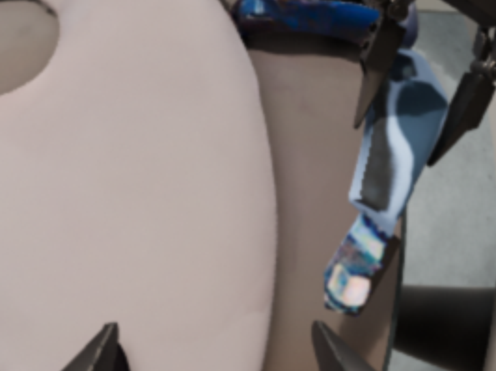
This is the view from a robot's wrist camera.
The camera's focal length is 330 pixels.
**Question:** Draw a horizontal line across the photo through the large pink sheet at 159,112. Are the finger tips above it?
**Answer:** No

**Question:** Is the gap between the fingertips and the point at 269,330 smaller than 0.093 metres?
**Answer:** No

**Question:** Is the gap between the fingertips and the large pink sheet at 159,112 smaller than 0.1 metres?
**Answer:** No

